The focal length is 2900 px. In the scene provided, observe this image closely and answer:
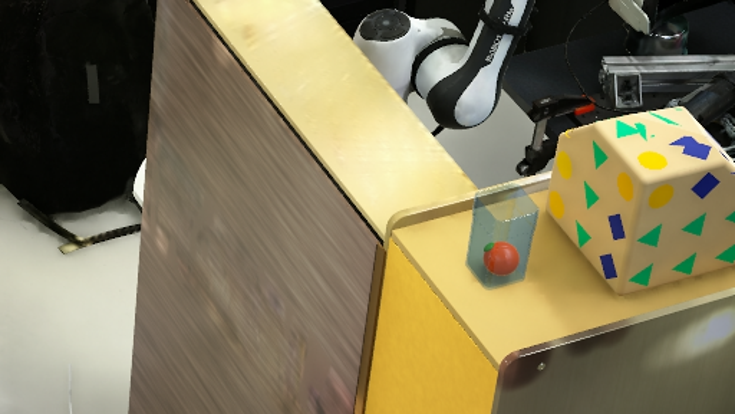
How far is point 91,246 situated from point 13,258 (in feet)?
0.45

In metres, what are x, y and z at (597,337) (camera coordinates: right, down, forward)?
(0.265, 0.149, 3.326)

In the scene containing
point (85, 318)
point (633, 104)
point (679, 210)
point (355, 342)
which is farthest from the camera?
point (85, 318)

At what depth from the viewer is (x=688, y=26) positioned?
430.6cm

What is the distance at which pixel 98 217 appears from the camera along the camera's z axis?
5.00 metres

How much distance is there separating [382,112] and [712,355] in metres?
0.54

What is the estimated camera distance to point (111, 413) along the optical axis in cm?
462.7

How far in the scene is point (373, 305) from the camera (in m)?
3.54

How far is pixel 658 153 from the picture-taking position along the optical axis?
3.34 meters

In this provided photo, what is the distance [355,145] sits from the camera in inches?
142.27

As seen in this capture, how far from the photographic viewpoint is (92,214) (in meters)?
5.01

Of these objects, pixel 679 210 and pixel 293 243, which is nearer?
pixel 679 210

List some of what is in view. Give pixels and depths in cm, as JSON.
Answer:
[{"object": "translucent container", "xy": [503, 216], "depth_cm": 340.6}, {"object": "large patterned cube", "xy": [639, 227], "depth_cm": 333.9}]

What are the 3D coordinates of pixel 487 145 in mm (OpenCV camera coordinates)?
(219, -111, 5279)

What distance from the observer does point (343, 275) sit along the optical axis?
359.1cm

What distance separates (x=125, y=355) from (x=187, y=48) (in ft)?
3.26

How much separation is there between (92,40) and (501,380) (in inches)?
70.95

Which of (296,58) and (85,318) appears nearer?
(296,58)
